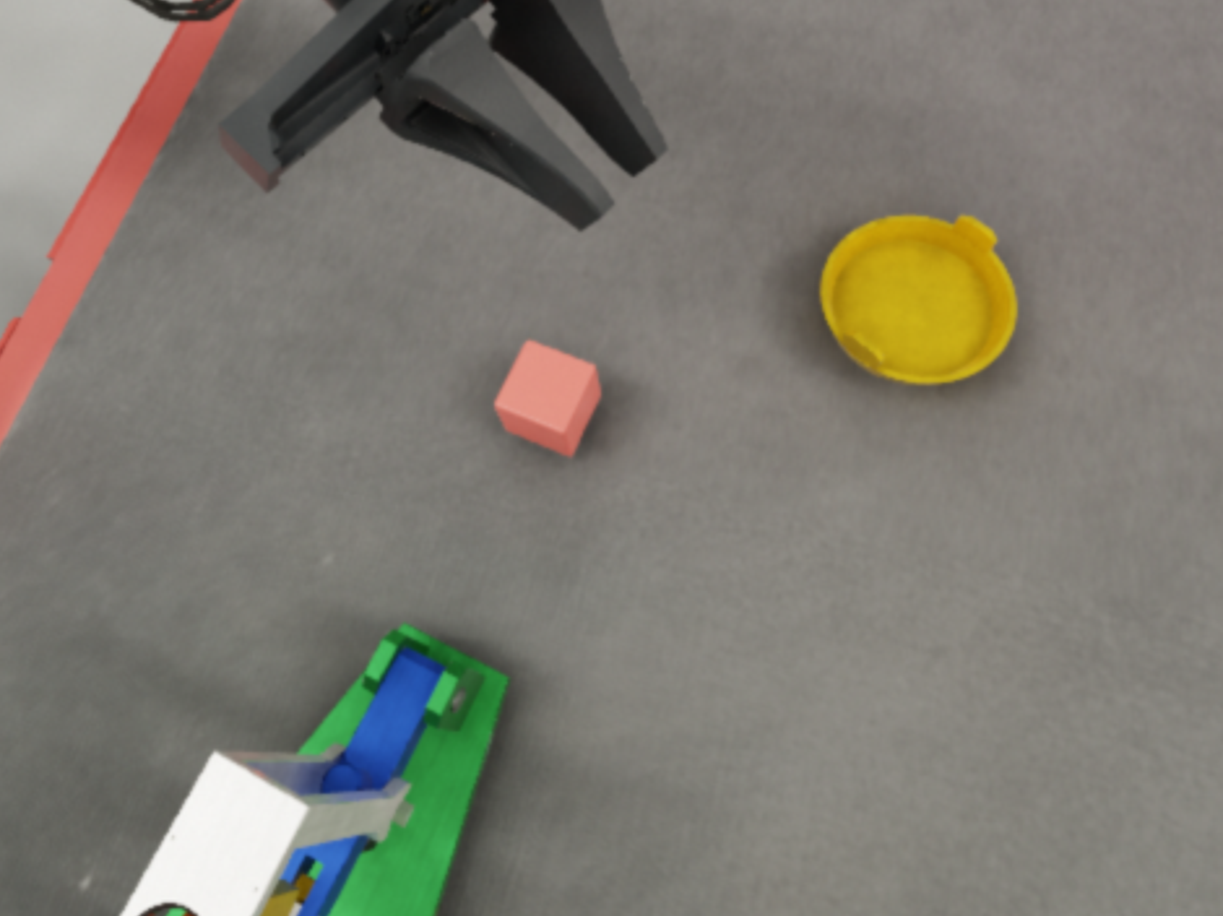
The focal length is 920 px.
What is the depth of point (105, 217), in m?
0.528
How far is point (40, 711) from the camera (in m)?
0.411
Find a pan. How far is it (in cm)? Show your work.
Location: (951, 308)
Endpoints: (822, 300), (1017, 300)
Apparent size = 1017 − 822 = 195 px
Actual size ≈ 8.7 cm
Depth = focal length × actual size / apparent size = 920 × 8.7 / 195 = 41.0 cm
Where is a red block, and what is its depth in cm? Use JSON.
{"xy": [558, 404], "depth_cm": 40.9}
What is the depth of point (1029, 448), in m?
0.420
